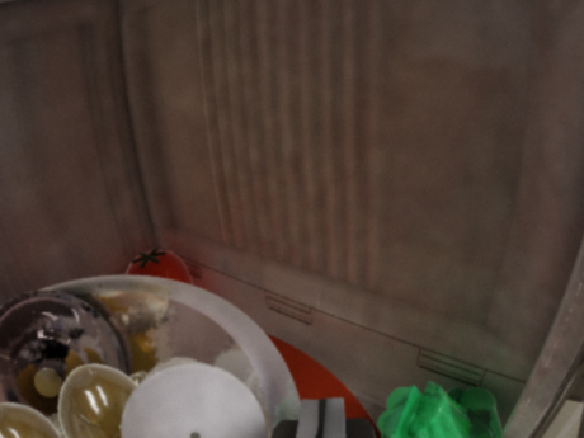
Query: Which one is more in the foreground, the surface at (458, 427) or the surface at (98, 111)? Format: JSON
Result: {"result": "surface at (458, 427)"}
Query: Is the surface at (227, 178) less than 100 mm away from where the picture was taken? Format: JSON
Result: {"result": false}
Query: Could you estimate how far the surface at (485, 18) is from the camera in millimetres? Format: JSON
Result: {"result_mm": 100}
